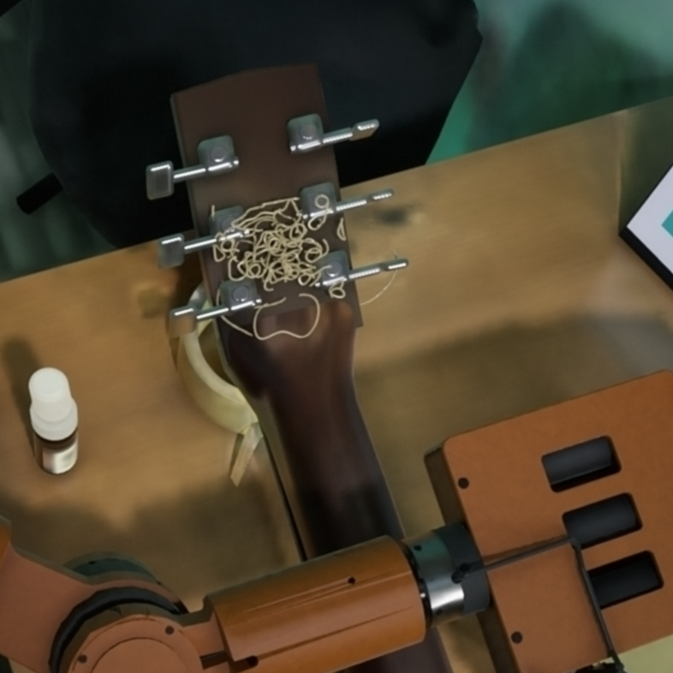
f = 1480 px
1. does the small bottle near 55,454 exceed 51cm in distance from the camera
Yes or no?
Yes
2. How far is it from the point at 518,350 over to the acoustic guitar near 264,335? In centimetres, please.
18cm
3. Please report the distance between the lens and the point at 186,6. In centimetres, please.
130cm
4. How far back from the lens is the point at 10,254? In centimetres, please.
164cm
5. Kindly provide the distance between the point at 190,364 and the point at 641,344. In centimetres, please.
29cm
6. Guess how far the acoustic guitar near 264,335 is from the lens. In centimetres, please.
82cm
